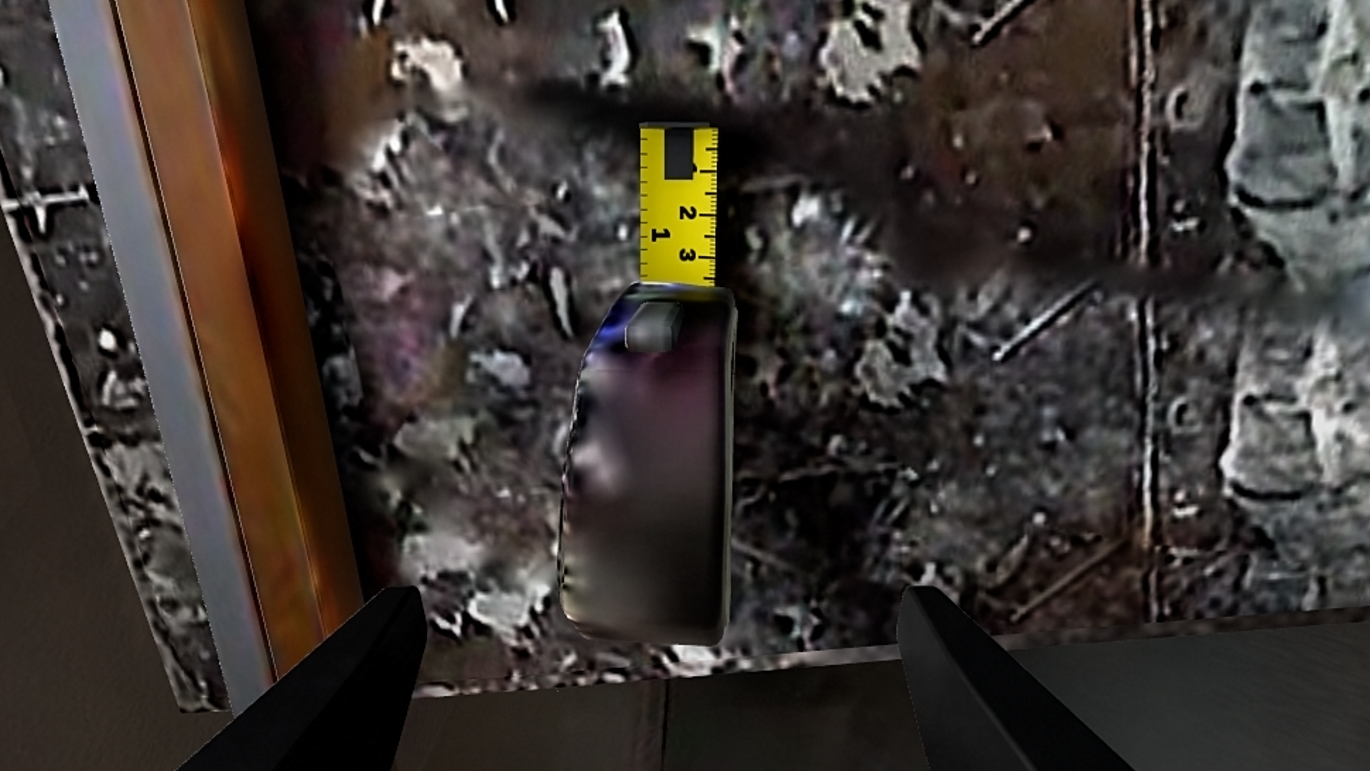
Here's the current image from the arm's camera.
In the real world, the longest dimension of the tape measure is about 4.4 inches.
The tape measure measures 1.2 inches across.
